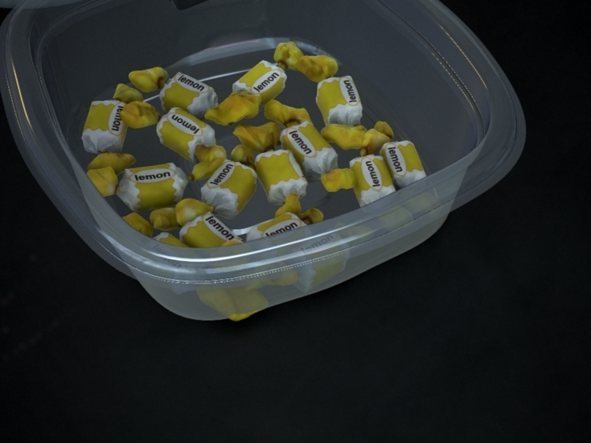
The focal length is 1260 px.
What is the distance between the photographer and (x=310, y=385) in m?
0.435

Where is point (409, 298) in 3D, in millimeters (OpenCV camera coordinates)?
(42, 28, 462)

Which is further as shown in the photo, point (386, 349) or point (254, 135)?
point (254, 135)

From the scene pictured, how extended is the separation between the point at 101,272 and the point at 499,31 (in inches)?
8.57

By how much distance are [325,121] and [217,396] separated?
136 millimetres

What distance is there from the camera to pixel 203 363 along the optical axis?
1.444ft

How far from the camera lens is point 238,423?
16.69 inches

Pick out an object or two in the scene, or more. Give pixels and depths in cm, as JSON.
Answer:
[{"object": "yellow wrapped sweet", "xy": [263, 86], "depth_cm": 51.6}]

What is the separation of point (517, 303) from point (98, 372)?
15.3 cm

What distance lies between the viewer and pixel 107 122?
1.632ft

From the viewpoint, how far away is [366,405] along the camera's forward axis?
16.95 inches

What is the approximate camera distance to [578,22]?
57.2 centimetres

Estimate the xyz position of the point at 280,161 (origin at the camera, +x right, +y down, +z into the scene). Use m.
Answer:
(-0.006, -0.023, 0.487)

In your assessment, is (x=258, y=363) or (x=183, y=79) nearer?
(x=258, y=363)

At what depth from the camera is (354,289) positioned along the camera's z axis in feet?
1.523

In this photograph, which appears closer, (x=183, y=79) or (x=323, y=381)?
(x=323, y=381)

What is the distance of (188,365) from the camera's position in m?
0.439

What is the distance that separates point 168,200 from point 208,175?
19mm
